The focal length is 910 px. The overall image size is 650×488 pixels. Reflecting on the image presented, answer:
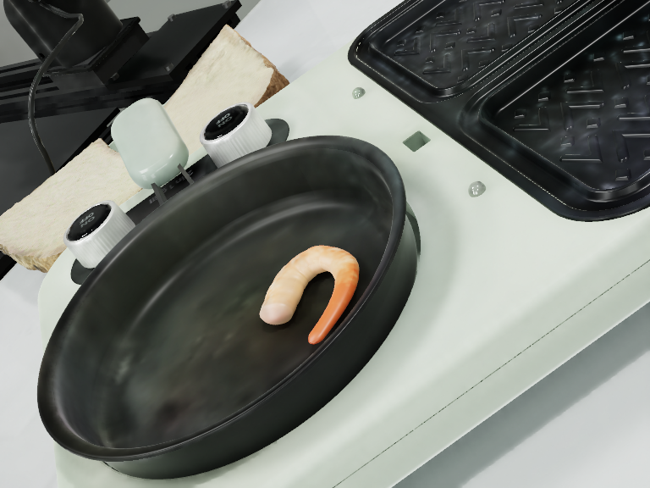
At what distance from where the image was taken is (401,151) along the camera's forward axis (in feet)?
1.261

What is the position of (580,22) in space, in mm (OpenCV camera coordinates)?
(109, -95, 389)

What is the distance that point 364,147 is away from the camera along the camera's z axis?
36.0cm

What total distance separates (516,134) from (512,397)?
11.3cm

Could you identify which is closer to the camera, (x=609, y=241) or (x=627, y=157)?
(x=609, y=241)

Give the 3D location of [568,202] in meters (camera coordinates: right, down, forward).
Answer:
(0.083, -0.014, 0.310)

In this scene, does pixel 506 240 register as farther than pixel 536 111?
No

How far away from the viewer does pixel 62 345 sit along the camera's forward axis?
1.225 ft

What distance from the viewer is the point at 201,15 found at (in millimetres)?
964

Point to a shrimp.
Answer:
[278,296]

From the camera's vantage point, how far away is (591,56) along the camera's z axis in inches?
14.77

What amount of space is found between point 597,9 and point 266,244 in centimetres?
17.5

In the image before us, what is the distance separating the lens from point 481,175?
1.124ft

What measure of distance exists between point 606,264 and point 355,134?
161 millimetres

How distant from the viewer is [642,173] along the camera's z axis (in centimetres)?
30.7

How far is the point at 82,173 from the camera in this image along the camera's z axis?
625 mm

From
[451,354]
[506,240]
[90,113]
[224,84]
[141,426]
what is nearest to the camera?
[451,354]

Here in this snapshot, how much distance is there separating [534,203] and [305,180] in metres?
0.119
